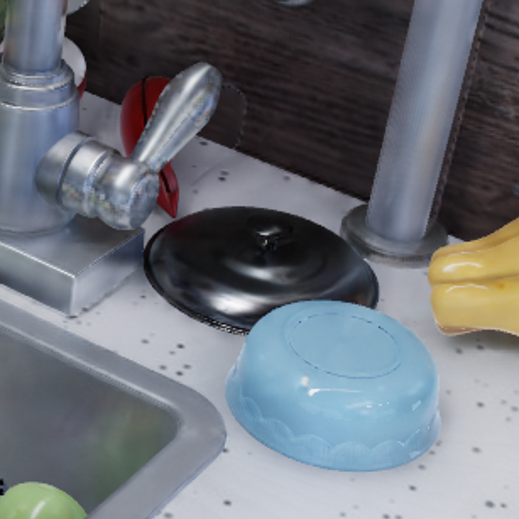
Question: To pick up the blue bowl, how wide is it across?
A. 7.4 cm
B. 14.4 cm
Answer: A. 7.4 cm

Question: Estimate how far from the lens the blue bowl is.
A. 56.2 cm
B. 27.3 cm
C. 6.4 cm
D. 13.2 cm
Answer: A. 56.2 cm

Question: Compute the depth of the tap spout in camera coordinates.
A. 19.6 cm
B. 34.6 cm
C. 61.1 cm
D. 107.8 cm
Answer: C. 61.1 cm

